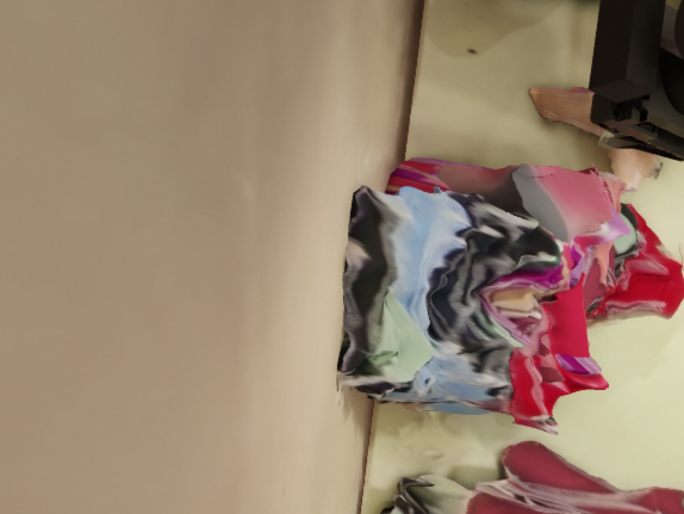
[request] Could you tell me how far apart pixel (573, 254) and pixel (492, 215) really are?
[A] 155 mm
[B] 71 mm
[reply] [B] 71 mm
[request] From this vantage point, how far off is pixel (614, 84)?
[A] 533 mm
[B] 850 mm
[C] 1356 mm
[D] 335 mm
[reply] [D] 335 mm
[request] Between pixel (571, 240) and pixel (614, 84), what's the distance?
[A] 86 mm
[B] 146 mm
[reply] [B] 146 mm
